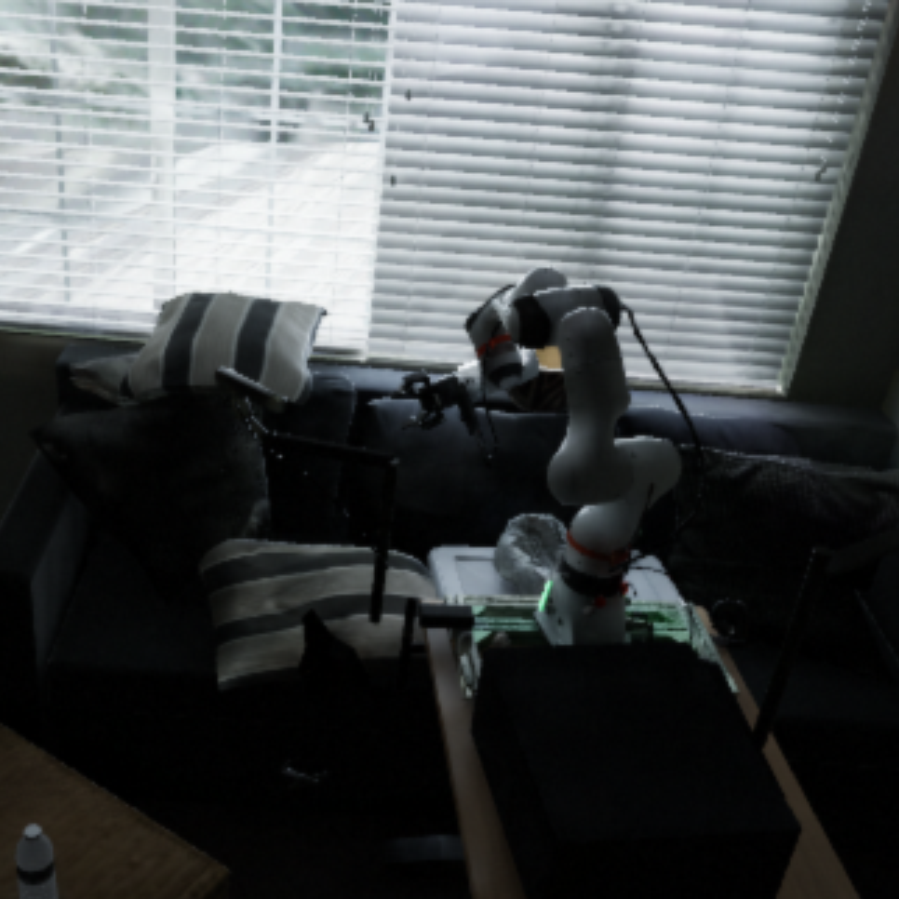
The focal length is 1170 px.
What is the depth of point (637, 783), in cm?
169.9
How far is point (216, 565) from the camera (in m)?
2.71
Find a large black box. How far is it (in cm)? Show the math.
Position in the image: (612, 791)
Endpoints: (491, 791), (773, 772)
Size in the image = sqrt((773 - 491)^2 + (791 - 772)^2) = 283 px
True size ≈ 42.3 cm
Distance from the camera = focal length * true size / size in the image = 1170 * 42.3 / 283 = 174.9 cm
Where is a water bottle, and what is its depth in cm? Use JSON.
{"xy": [29, 858], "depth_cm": 196.8}
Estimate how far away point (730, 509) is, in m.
2.82
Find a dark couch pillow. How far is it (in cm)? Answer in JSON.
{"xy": [171, 476], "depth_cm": 271.2}
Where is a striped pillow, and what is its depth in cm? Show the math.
Position in the image: (219, 325)
Endpoints: (145, 343), (312, 349)
Size in the image = sqrt((312 - 145)^2 + (349 - 343)^2) = 167 px
True size ≈ 39.8 cm
Distance from the camera = focal length * true size / size in the image = 1170 * 39.8 / 167 = 278.8 cm
